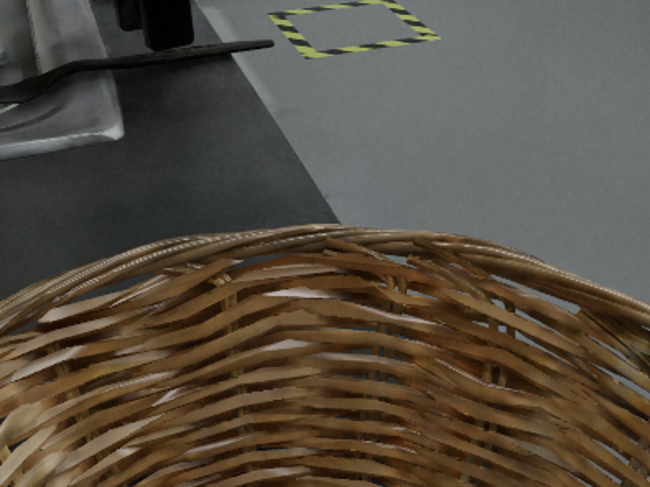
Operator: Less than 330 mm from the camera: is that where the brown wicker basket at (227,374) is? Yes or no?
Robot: Yes.
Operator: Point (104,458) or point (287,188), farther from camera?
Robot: Point (287,188).
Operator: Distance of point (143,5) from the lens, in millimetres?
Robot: 436 mm.
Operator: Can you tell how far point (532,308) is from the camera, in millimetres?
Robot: 198 mm.
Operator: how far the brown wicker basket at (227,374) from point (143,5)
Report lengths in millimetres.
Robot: 263 mm.
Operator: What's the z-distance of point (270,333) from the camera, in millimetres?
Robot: 215 mm.
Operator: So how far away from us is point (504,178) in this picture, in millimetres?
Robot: 2260 mm.
